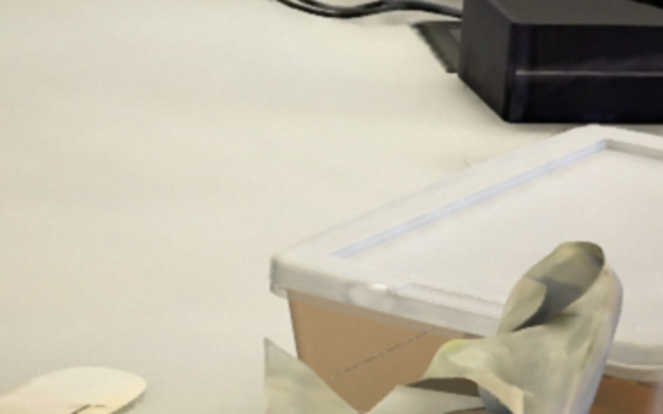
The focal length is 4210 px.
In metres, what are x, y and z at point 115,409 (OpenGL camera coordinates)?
(-0.104, -0.098, -2.039)

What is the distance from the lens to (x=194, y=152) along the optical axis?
2.52 meters

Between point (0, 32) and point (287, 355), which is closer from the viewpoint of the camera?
point (287, 355)

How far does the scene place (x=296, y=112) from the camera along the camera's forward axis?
2.63 meters

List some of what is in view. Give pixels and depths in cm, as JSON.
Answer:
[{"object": "tissue", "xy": [550, 392], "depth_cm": 161.2}]

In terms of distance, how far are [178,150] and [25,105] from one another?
5.05 inches

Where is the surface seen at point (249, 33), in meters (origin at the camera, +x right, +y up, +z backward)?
(-0.055, 0.116, -2.830)

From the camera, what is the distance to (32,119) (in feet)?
8.44

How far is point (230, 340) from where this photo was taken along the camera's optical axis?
2172mm

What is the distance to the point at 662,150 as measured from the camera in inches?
83.58

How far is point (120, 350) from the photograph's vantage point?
214.2 cm

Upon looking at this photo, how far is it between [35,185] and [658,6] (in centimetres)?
167.3

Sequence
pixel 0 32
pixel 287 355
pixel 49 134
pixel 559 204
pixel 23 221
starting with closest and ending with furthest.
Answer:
pixel 287 355 → pixel 559 204 → pixel 23 221 → pixel 49 134 → pixel 0 32

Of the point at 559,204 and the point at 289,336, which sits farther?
the point at 289,336

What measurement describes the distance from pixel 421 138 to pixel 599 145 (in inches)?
18.52

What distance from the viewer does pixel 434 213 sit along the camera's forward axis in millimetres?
1983

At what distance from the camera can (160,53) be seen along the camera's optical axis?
9.055 ft

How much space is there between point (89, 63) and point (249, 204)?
32.9 cm
